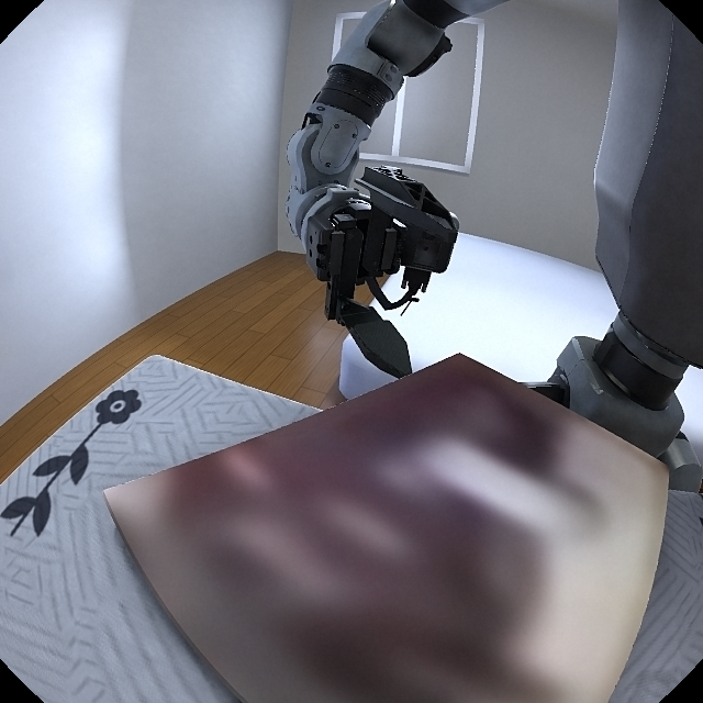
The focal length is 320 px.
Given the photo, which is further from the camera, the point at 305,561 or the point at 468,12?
the point at 468,12

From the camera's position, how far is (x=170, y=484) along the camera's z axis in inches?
2.81

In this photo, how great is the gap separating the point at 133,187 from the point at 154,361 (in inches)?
72.15

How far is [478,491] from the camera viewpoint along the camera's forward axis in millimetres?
79

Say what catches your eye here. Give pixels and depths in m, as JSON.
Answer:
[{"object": "flat box", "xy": [357, 550], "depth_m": 0.064}]

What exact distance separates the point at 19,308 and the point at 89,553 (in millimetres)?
1620

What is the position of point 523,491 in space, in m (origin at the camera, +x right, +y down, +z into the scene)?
(0.050, 0.041, 0.078)

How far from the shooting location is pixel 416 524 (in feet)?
0.230

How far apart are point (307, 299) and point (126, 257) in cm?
117.2

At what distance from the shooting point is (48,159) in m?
0.774

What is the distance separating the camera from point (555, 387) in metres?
0.249

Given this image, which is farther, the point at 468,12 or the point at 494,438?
the point at 468,12

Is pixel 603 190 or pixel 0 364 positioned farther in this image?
pixel 0 364

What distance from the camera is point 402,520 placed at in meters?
0.071

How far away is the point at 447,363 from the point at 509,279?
51.35 inches

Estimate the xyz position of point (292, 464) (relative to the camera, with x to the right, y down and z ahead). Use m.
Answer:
(-0.016, 0.031, 0.084)

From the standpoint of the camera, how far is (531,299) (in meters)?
1.054

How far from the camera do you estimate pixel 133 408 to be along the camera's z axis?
117 millimetres
